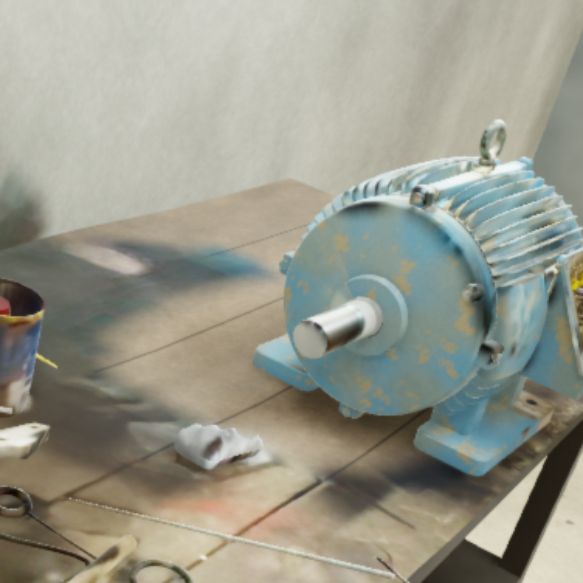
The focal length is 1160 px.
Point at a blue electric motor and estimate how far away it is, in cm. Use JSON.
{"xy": [473, 265], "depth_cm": 128.0}
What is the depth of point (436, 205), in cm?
132.3
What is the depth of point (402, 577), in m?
1.152
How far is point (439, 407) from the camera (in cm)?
139.7
